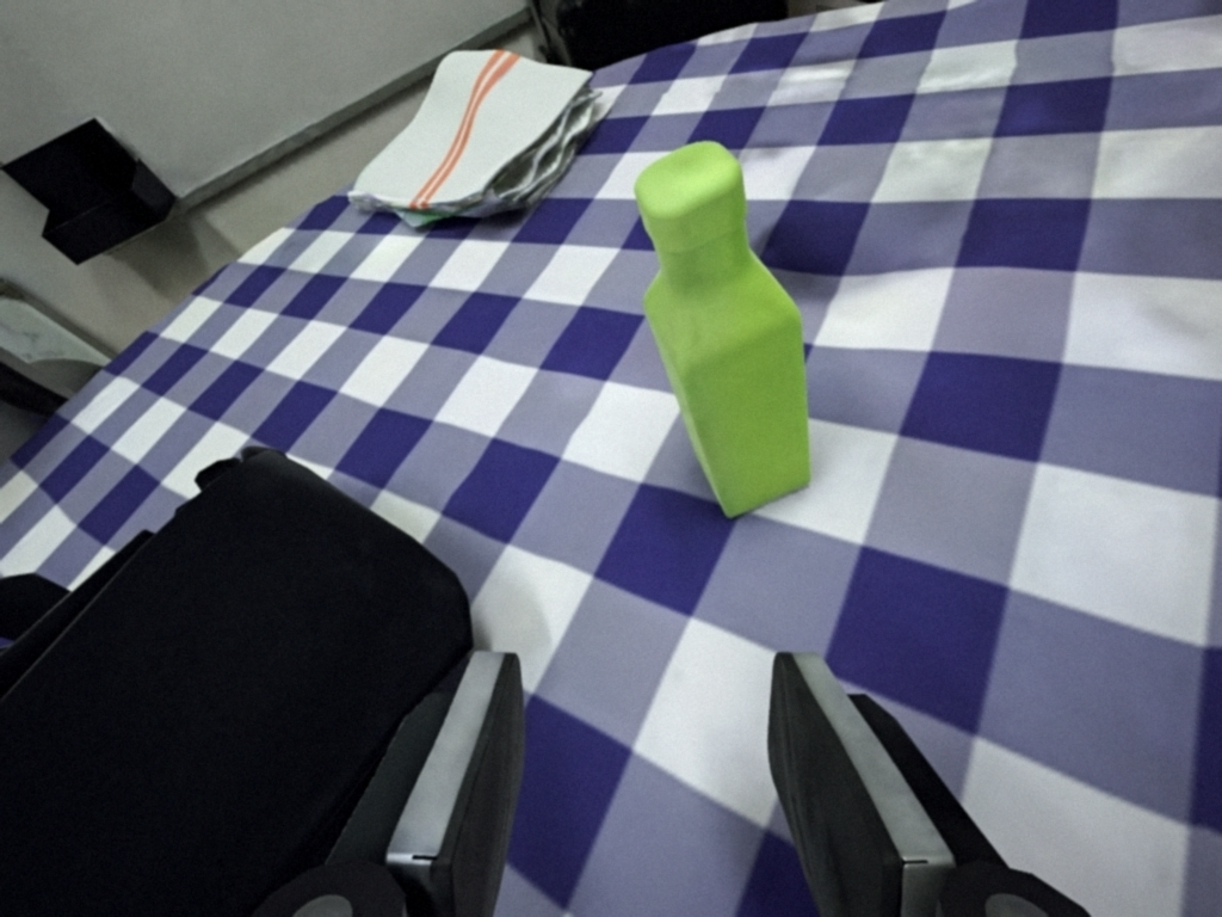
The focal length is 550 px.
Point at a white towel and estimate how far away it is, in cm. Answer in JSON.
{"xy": [471, 131], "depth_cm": 38.4}
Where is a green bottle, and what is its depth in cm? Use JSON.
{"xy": [702, 291], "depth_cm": 12.5}
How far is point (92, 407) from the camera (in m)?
0.41
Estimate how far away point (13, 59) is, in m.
0.95
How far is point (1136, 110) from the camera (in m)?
0.24
